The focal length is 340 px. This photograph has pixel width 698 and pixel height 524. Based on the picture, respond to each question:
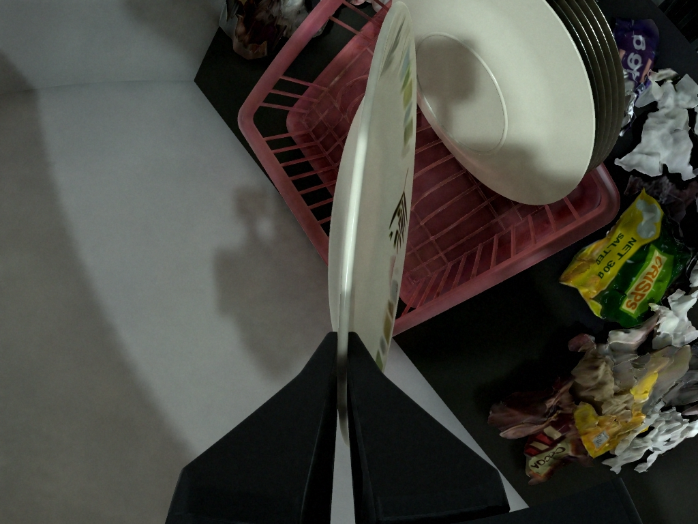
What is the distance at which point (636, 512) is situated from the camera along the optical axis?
2.7 cm

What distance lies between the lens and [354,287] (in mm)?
200

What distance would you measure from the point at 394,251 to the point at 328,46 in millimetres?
350

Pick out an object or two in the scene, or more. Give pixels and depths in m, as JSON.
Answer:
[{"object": "dark snack wrapper", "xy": [245, 16], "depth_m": 0.399}, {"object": "white plate", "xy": [365, 177], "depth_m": 0.192}, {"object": "pink plastic dish rack", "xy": [420, 314], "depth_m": 0.359}, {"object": "green yellow chips bag", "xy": [631, 269], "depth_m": 0.285}, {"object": "large tissue", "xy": [665, 125], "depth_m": 0.220}]

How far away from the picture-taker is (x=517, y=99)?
199mm

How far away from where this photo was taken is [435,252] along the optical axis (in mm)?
452

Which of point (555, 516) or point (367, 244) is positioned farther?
point (367, 244)

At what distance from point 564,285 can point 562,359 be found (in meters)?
0.11

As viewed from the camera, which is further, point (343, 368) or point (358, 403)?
point (343, 368)

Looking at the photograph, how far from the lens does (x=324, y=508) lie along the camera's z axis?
0.249 feet

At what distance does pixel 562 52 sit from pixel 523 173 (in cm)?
12.2

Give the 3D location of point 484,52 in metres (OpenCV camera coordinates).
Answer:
(0.095, -0.146, 0.193)

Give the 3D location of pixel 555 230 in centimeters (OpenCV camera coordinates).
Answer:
(19.0, -2.9, 27.3)

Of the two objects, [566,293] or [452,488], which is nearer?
[452,488]

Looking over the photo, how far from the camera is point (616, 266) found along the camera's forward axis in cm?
30.5

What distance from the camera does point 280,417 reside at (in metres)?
0.06

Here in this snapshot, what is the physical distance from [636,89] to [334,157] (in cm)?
41.5

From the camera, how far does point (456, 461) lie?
1.71 inches
